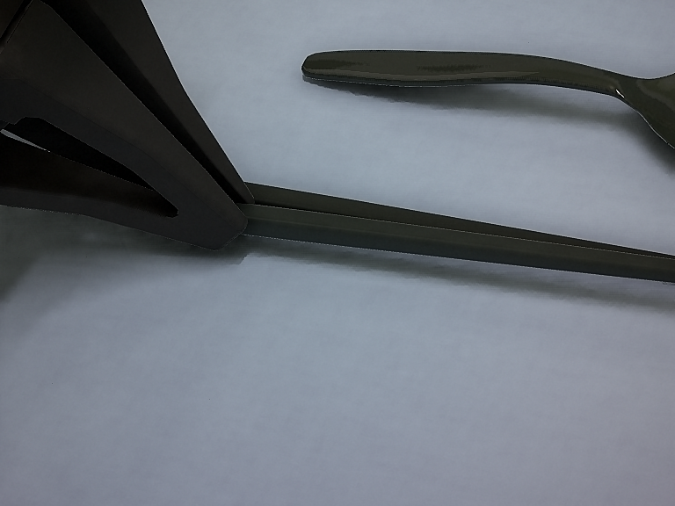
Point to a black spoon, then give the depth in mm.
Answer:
[440, 72], 661 mm

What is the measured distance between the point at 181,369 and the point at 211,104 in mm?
86

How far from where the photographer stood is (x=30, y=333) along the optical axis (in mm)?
644

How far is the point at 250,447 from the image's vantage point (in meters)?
0.607

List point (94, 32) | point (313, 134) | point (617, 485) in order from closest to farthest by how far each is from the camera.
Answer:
point (617, 485) < point (94, 32) < point (313, 134)

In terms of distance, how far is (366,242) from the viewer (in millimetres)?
627

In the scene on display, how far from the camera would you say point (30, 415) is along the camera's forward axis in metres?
0.627

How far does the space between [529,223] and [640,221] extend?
0.084 feet

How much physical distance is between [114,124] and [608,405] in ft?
0.410

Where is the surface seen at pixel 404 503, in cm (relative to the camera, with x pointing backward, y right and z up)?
(-58.7, 1.4, -5.4)

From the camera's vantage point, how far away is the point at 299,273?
0.639m

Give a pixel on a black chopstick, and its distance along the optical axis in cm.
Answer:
[563, 260], 60.7 cm

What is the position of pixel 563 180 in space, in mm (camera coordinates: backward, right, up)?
(-642, 53, 17)

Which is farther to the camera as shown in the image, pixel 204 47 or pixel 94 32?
pixel 204 47

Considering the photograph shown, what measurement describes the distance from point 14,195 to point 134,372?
1.99 inches

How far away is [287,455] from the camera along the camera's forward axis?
603mm

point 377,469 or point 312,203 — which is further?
point 312,203

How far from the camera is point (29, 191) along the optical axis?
0.636 meters

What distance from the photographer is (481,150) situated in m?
0.654
